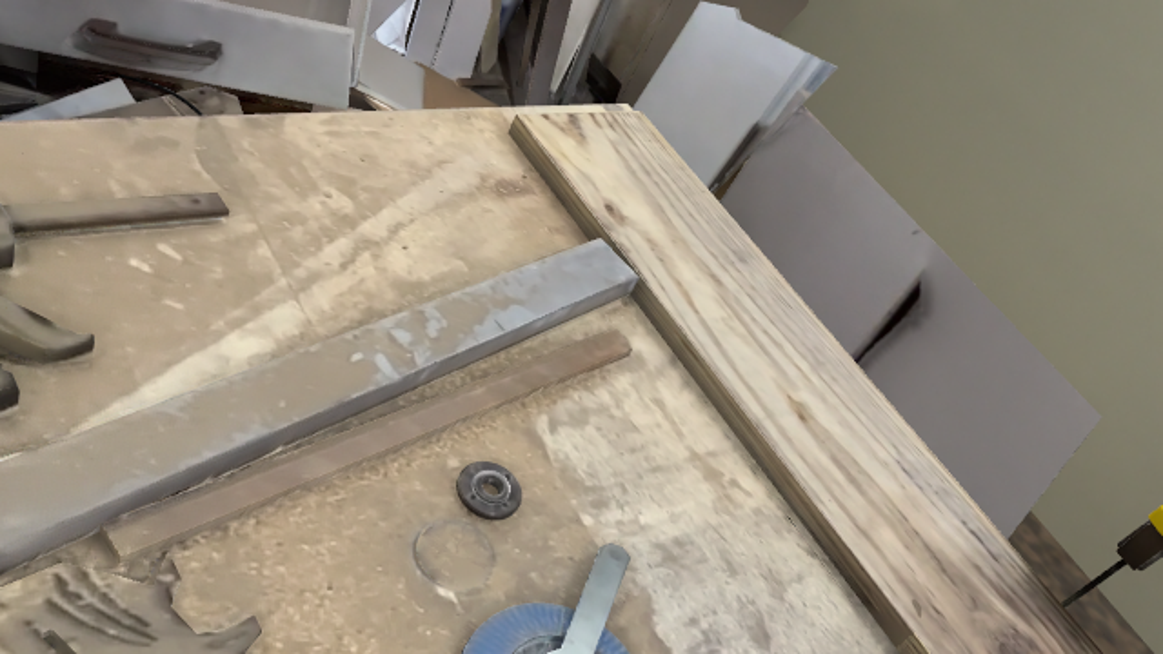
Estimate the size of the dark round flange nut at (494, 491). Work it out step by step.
Physical size ≈ 4.1 cm
Edge pixels: (456, 491), (521, 491)
Size in pixels = 521 - 456 = 65 px
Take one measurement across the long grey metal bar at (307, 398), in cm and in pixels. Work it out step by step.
Physical size ≈ 5.1 cm
Edge pixels: (287, 354), (322, 432)
Size in pixels = √((322 - 287)² + (432 - 354)²) = 85 px
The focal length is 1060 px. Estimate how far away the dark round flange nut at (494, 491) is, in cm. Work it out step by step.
Depth = focal length · physical size / size in pixels = 1060 · 4.1 / 65 = 66.9 cm
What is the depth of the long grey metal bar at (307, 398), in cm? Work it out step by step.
Depth = focal length · physical size / size in pixels = 1060 · 5.1 / 85 = 63.6 cm
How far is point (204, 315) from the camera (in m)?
0.65
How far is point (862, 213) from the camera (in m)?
2.15
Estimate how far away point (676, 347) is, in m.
0.79
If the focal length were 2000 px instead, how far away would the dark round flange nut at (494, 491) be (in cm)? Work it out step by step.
Depth = focal length · physical size / size in pixels = 2000 · 4.1 / 65 = 126.2 cm
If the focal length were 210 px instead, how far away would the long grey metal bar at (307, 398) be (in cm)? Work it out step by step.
Depth = focal length · physical size / size in pixels = 210 · 5.1 / 85 = 12.6 cm
